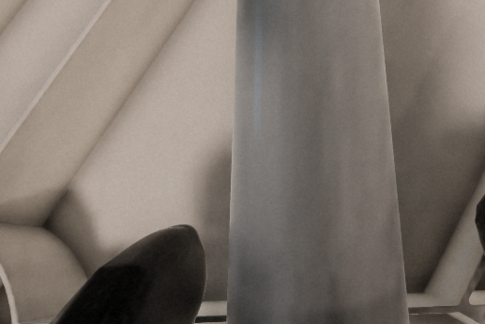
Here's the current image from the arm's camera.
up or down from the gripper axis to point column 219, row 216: down
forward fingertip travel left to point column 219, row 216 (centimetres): 4
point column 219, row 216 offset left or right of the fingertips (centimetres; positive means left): +4
